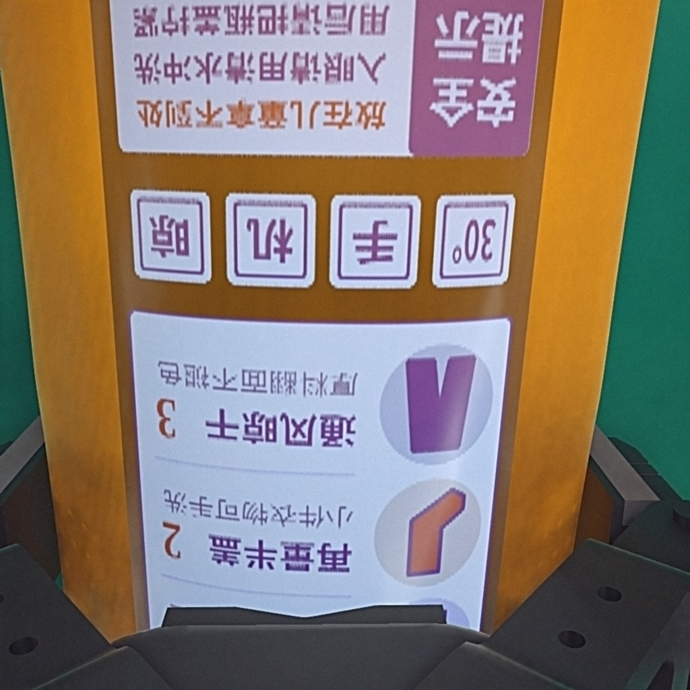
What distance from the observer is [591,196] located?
0.09 metres

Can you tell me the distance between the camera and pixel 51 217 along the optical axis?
0.09 m

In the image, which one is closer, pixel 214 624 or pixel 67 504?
pixel 214 624

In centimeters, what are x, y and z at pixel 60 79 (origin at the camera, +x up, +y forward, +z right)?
(2.9, 8.3, -3.1)

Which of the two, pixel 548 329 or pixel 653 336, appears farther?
pixel 653 336

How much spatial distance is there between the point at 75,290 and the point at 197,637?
4.2cm

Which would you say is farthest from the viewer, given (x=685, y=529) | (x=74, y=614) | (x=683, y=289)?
(x=683, y=289)

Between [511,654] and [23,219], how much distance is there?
77mm

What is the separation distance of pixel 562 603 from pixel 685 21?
0.12 metres

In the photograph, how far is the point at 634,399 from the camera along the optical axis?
0.16 metres

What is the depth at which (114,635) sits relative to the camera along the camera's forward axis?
10.6 centimetres

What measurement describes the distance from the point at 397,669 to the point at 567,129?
59mm

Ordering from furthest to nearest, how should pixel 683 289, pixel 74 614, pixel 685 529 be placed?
1. pixel 683 289
2. pixel 685 529
3. pixel 74 614

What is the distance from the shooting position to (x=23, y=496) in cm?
11.5

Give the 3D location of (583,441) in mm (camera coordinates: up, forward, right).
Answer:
(-13, 108, 33)

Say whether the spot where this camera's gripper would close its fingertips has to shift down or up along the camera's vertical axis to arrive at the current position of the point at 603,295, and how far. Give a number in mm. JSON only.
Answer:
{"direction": "up", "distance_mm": 27}

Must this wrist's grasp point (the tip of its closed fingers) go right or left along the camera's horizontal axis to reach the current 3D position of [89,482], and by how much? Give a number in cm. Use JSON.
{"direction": "left", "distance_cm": 2.7}

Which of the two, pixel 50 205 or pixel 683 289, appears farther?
pixel 683 289

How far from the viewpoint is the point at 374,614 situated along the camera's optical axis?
86 mm

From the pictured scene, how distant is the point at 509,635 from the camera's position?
0.234ft

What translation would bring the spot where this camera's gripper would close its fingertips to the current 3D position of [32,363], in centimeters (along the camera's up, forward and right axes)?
(1.6, 0.6, -5.8)

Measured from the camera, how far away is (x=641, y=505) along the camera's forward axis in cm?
10.9

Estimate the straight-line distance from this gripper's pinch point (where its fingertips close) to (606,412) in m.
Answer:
0.06

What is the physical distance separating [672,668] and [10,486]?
9.0cm

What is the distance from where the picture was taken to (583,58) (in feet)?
0.27

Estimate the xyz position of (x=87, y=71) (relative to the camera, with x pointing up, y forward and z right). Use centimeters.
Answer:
(2.9, 8.1, -2.7)
